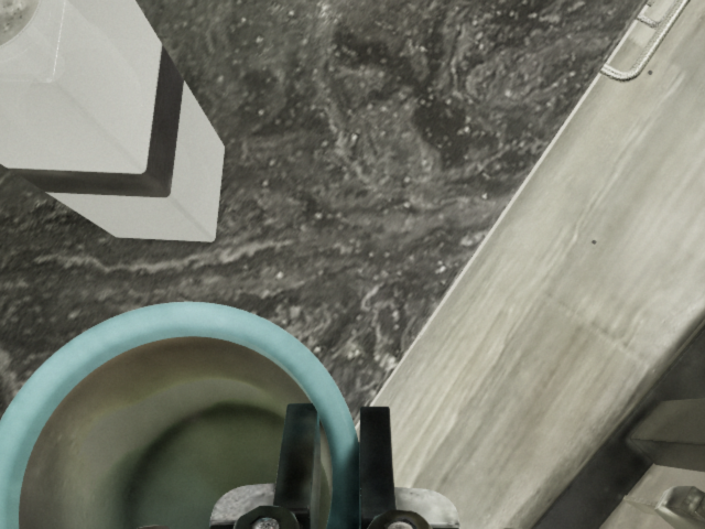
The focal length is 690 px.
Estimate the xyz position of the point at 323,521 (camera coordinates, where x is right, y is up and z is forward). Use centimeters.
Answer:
(-0.9, -8.1, 21.7)

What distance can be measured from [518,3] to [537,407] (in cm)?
90.4

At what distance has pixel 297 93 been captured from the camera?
315 millimetres

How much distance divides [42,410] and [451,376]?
1016 millimetres

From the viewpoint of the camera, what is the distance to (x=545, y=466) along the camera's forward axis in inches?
43.31

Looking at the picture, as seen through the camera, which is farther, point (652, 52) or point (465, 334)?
point (465, 334)

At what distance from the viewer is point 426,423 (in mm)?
1122

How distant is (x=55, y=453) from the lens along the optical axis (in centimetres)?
17.1

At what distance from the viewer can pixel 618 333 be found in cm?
113.8

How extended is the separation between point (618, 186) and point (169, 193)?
1.09 m

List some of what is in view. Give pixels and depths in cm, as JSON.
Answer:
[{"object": "drawer handle", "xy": [614, 76], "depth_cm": 44.5}]

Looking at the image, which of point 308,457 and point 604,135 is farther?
point 604,135

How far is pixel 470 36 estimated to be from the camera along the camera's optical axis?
317 mm

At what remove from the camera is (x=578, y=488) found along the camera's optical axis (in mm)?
1011

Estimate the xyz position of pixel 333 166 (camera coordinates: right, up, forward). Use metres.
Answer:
(-0.009, 0.044, 0.307)

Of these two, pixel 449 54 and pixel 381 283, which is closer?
pixel 381 283

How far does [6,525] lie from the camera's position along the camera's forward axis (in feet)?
0.48

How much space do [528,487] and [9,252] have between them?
97.0 centimetres
